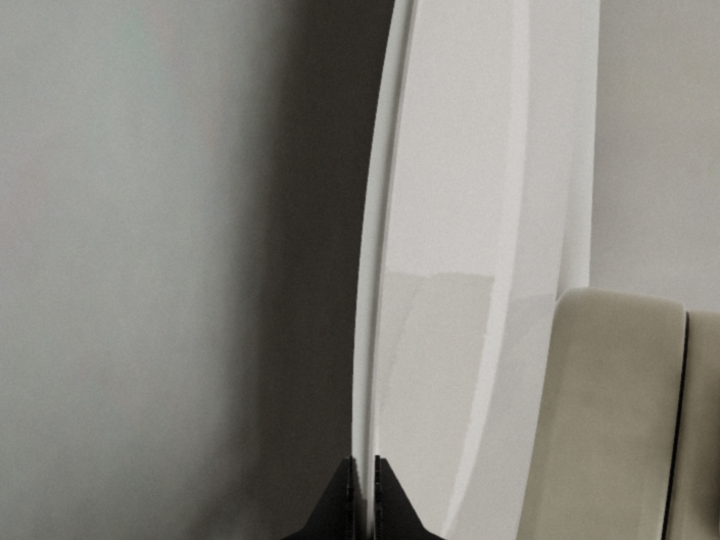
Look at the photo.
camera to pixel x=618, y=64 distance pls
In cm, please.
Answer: 72 cm, roughly.
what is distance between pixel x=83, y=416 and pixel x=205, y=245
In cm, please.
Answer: Straight line: 3 cm.
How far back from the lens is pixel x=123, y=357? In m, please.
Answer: About 0.12 m from the camera.
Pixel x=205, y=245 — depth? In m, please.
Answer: It's about 0.14 m away.
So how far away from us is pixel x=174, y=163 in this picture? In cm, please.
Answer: I'd say 13 cm.
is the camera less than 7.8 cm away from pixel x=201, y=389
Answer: no
